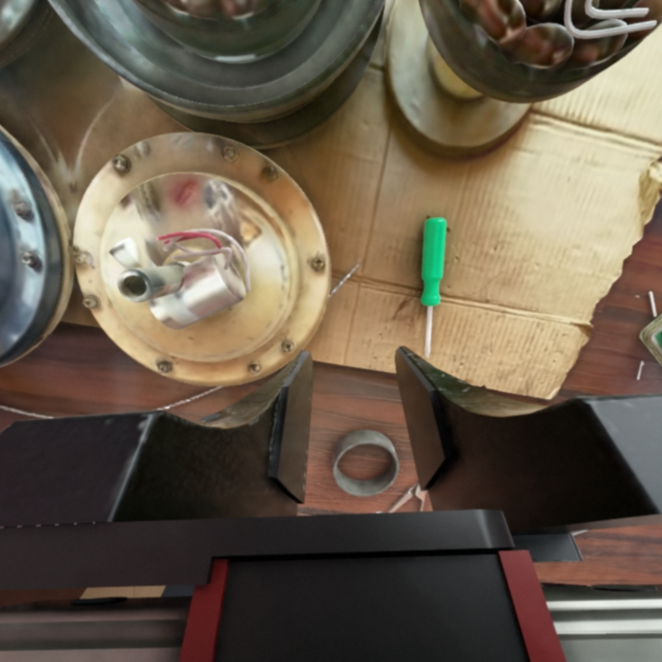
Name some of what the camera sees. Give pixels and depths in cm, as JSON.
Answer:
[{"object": "grey ring", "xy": [370, 486], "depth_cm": 31.6}, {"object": "green screwdriver", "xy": [431, 269], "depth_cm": 24.7}, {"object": "cream fan motor", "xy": [243, 254], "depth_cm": 15.6}]

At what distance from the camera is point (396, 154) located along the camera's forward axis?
24.0cm

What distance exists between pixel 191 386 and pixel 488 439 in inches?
11.47

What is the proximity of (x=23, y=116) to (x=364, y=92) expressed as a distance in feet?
0.851

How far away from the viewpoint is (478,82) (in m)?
0.156

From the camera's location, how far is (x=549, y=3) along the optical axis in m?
0.127

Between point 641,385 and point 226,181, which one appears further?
point 641,385

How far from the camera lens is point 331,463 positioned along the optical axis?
319 mm

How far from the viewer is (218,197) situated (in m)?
0.185

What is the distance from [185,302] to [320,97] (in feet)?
0.558

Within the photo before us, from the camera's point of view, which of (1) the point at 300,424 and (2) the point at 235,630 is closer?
(2) the point at 235,630

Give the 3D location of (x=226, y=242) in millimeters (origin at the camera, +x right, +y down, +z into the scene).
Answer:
(-67, -57, 188)

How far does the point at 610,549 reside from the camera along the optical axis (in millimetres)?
370

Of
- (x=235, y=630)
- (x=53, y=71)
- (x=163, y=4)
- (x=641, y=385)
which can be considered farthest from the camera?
(x=641, y=385)

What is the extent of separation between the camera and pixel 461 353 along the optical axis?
28.6 cm

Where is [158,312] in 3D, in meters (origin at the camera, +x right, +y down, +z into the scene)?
(-0.096, -0.010, 0.162)

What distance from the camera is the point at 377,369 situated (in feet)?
0.943

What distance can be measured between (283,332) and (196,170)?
0.126 metres
